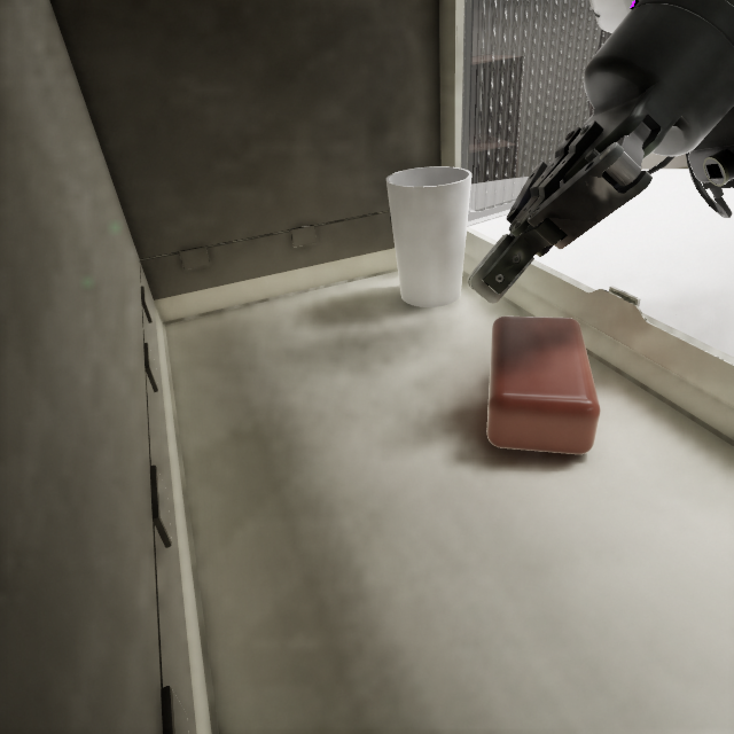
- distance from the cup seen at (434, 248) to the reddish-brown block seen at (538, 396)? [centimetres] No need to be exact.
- 18 cm
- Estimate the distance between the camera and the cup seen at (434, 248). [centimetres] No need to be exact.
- 40 cm
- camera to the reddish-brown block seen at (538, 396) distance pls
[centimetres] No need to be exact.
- 26 cm
